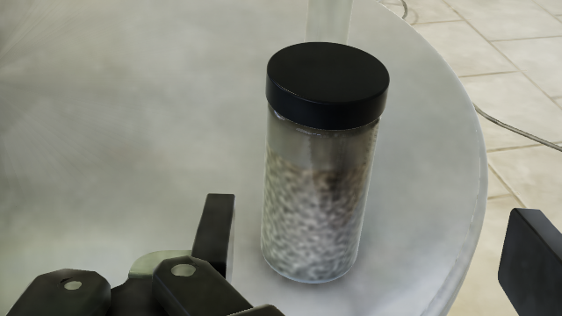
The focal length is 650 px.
### Find the depth of point <201, 75>.
Around 401 millimetres.

### Tell me the distance between the camera and point <497, 65>.
Around 1738 millimetres.

### Which of these is closer to the viewer: point <243, 276> or point <510, 198>?
Point <243, 276>.

### Distance of point <510, 198> relative to point <497, 65>?
Around 564 millimetres.

### Please report the distance between the lens and point <356, 119>.
Around 222 millimetres.

### What distance is point <22, 237> from the camera at?
Around 283 millimetres.

### Guess how far point <430, 233> is from the lens.
Around 303 millimetres.

